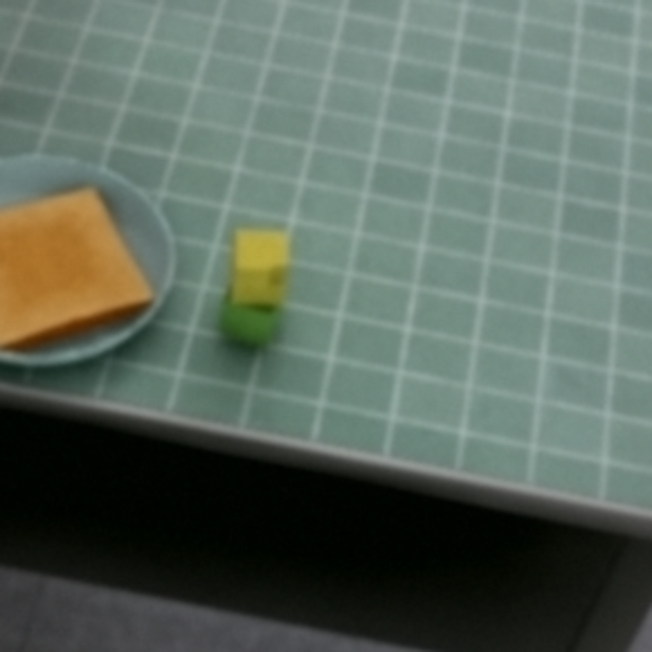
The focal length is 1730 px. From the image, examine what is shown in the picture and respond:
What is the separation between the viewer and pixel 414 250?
1.23 metres

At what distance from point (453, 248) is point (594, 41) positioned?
273 mm

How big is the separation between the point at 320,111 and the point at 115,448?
0.990ft

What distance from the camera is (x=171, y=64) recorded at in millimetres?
1323

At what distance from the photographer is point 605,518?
3.661 ft

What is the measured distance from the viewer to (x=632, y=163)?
1.32 m

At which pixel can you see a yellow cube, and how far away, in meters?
[268, 277], 1.113 meters

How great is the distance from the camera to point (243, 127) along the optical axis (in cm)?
128.9

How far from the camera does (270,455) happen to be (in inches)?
44.11

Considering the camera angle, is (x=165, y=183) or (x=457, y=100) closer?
(x=165, y=183)

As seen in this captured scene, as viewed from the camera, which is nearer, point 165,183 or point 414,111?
point 165,183

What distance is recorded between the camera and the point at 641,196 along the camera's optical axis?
4.246ft

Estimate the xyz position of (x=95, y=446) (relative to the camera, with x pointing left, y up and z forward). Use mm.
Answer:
(163, -85, 1223)

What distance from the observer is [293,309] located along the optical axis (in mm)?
1180

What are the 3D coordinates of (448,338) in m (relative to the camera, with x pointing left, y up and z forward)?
(-0.084, -0.008, 1.181)

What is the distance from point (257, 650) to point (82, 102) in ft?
2.50

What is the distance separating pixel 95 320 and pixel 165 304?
57 mm
